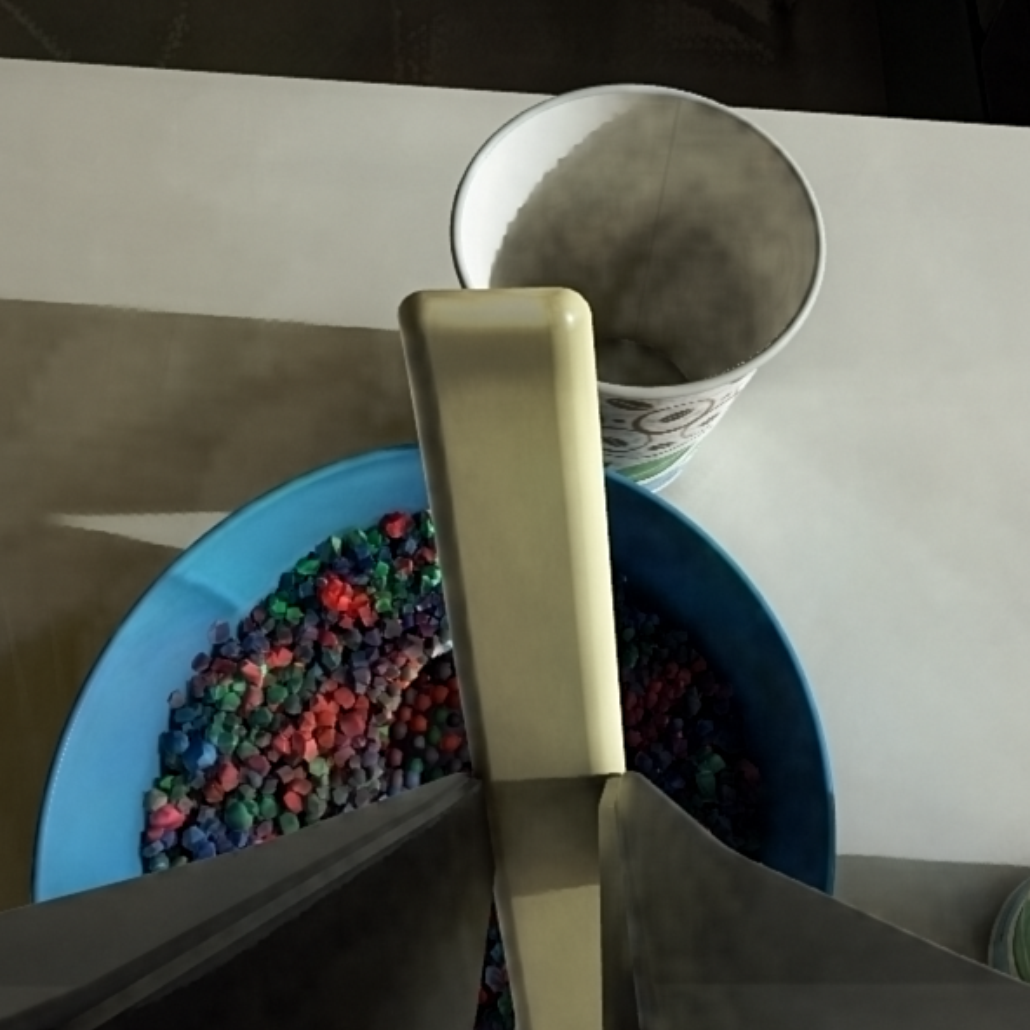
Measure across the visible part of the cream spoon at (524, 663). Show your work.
Real size ≈ 1.2 cm
Edge pixels: (456, 669), (615, 656)
Size in pixels = √((615 - 456)² + (669 - 656)²) = 160 px
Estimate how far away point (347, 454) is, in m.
0.352
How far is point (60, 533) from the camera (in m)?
0.334
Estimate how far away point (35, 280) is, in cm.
37.1
